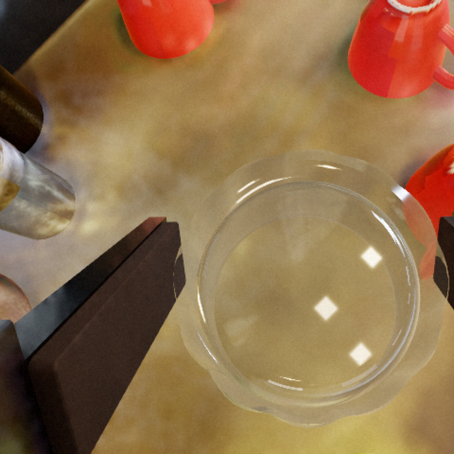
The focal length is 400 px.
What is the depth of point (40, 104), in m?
0.272
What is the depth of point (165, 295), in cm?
7.5
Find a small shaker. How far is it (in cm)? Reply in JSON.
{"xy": [53, 211], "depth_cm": 23.4}
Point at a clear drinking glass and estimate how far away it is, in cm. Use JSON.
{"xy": [336, 307], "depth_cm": 7.6}
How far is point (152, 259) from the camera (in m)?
0.069
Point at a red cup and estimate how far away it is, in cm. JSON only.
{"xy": [392, 36], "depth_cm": 22.6}
